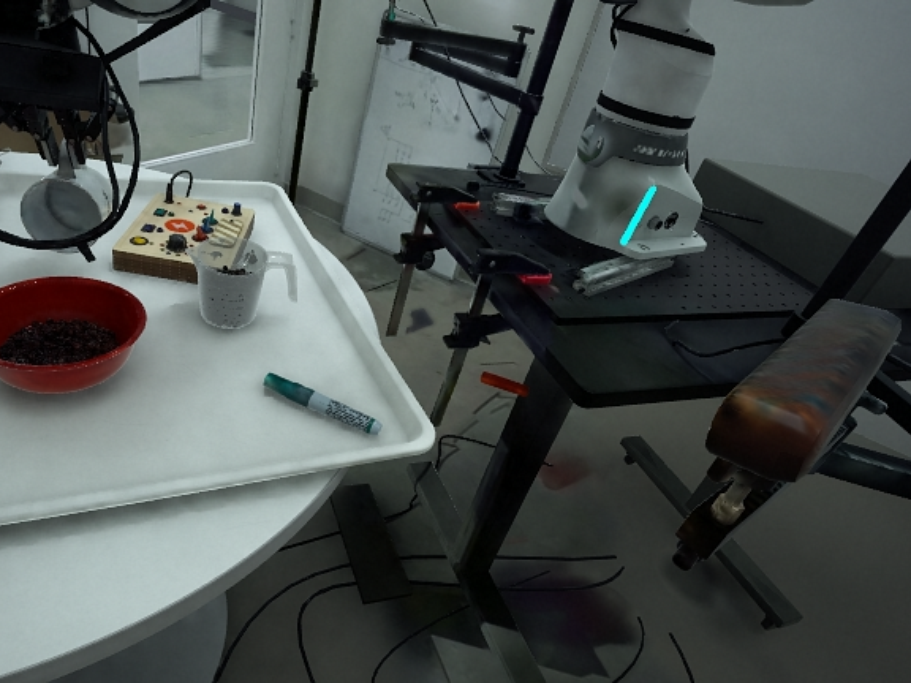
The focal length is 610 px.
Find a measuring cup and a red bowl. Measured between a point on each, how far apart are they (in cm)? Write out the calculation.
Measuring cup: pixel (215, 296), depth ~ 69.7 cm
Red bowl: pixel (109, 301), depth ~ 66.2 cm
Offset in the image plane ~ 10.7 cm
Depth offset = 69.7 - 66.2 = 3.5 cm
Total distance = sqrt(offset in the image plane**2 + depth offset**2) = sqrt(10.7**2 + 3.5**2) = 11.3 cm
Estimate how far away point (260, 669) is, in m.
1.13
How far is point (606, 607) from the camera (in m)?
1.39
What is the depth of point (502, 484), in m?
1.13
